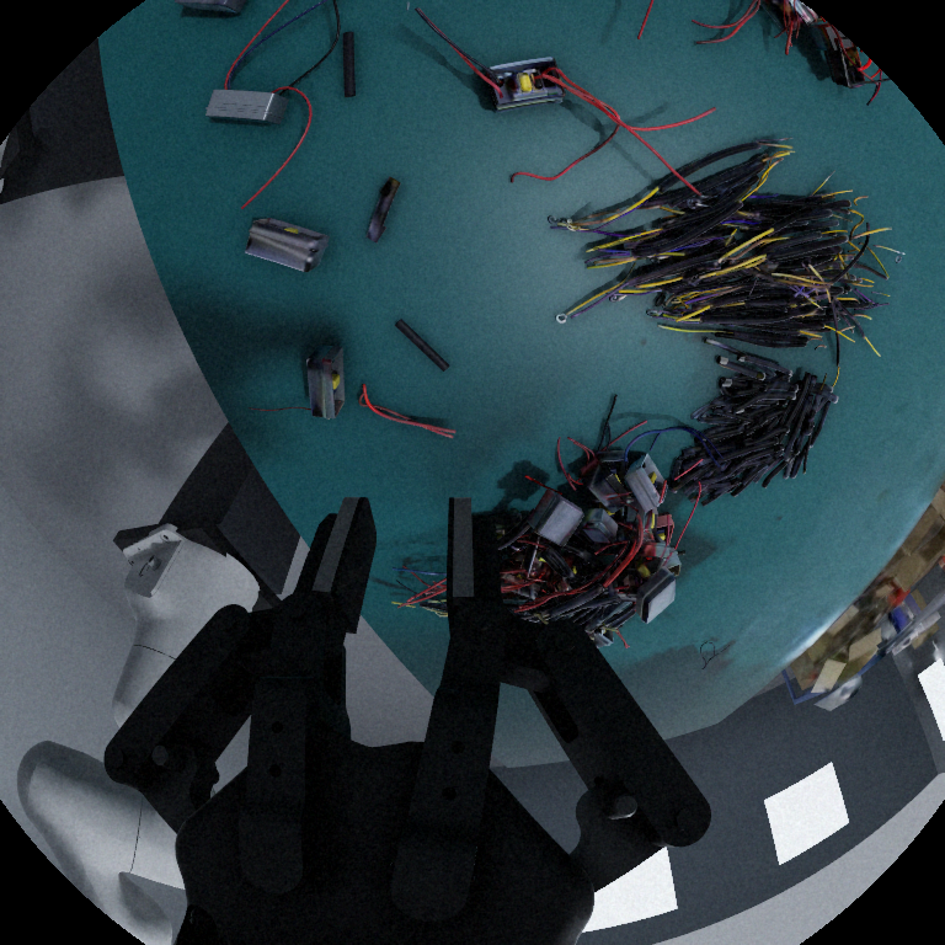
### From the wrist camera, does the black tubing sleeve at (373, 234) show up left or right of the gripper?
left

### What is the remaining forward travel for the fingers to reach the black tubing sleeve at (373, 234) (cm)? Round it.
17cm

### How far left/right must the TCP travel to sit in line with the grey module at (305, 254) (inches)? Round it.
3in left

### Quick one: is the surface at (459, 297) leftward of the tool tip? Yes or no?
no

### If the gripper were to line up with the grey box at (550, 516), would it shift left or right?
right

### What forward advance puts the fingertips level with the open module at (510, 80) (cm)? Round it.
17cm

